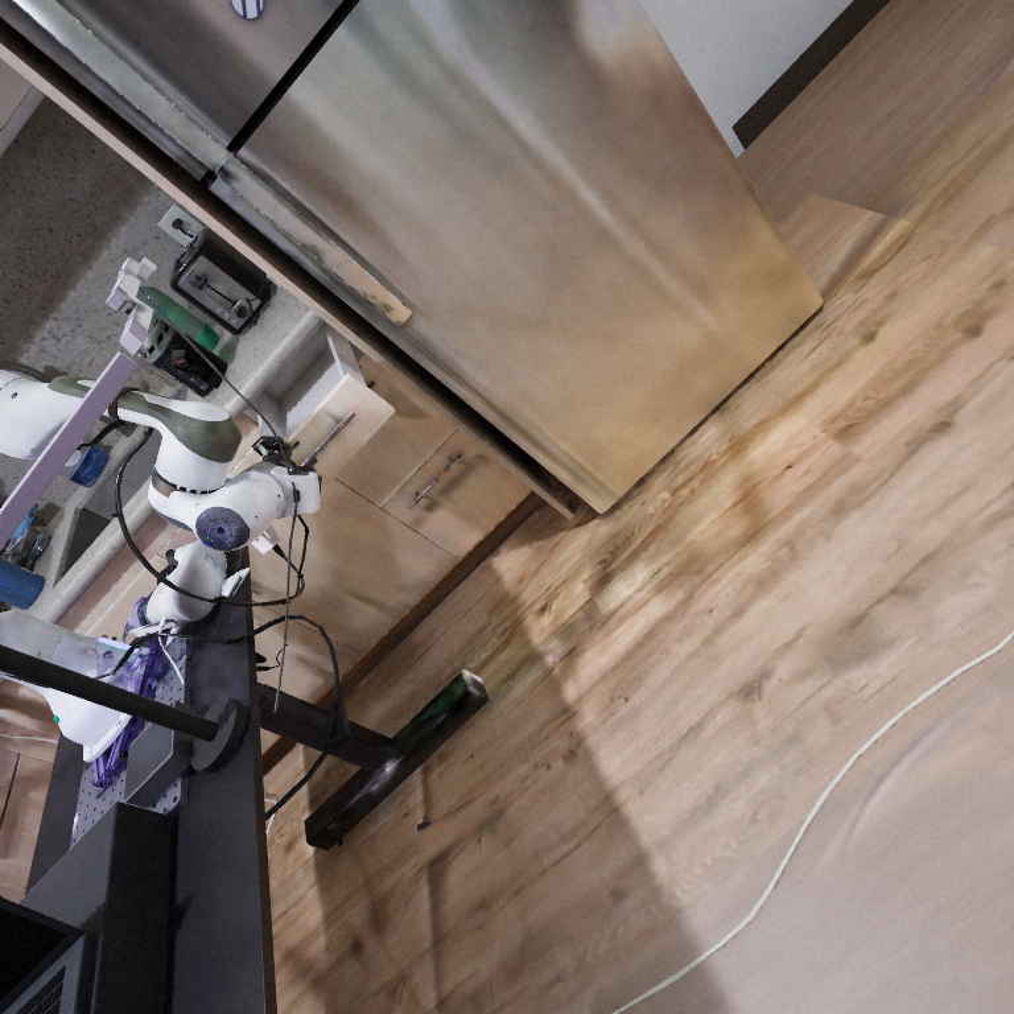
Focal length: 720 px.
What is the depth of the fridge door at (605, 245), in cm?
150.9
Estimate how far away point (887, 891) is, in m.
1.080
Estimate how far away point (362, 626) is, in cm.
205.4
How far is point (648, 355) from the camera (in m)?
1.653
